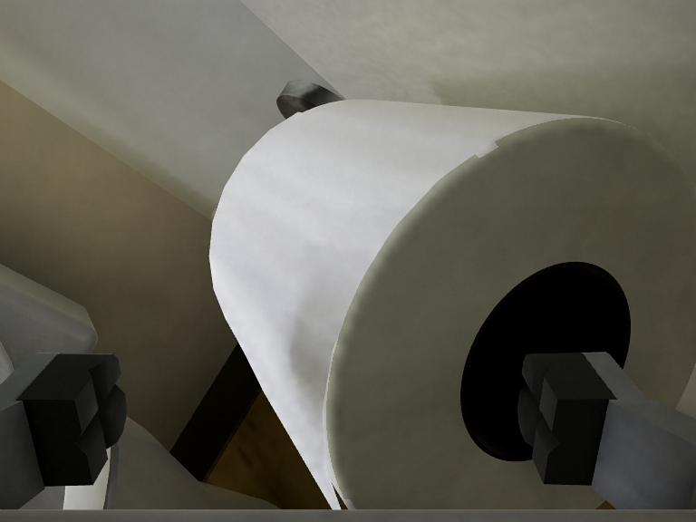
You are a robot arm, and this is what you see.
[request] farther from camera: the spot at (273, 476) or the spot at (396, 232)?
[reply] It would be the spot at (273, 476).
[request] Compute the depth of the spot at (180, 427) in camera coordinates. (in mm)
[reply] About 1141 millimeters from the camera.
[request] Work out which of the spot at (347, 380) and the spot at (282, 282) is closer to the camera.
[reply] That's the spot at (347, 380).
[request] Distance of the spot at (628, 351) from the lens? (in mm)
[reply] It's about 133 millimeters away.
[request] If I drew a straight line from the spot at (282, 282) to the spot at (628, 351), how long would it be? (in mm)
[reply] Best guess: 82 millimeters.
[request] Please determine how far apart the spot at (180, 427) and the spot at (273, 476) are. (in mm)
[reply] I'd say 247 millimeters.
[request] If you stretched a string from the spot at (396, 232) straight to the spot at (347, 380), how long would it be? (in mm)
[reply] The distance is about 28 millimeters.
